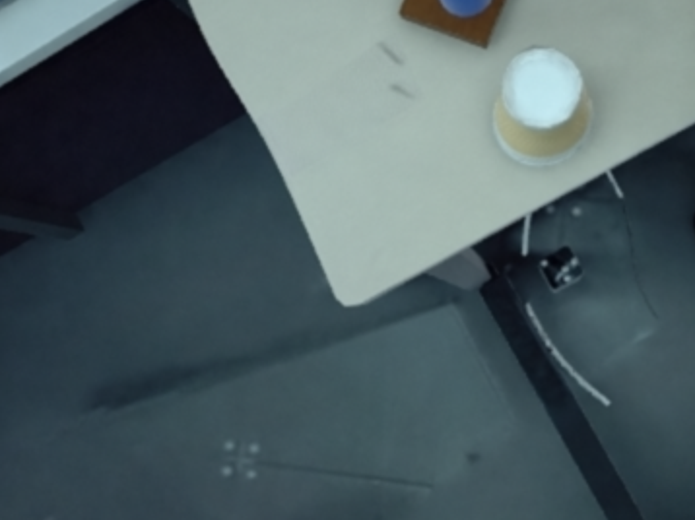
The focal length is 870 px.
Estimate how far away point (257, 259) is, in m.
1.46
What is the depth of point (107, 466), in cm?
147.9
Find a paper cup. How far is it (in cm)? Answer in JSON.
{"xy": [544, 130], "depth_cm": 56.0}
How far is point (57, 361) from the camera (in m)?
1.50
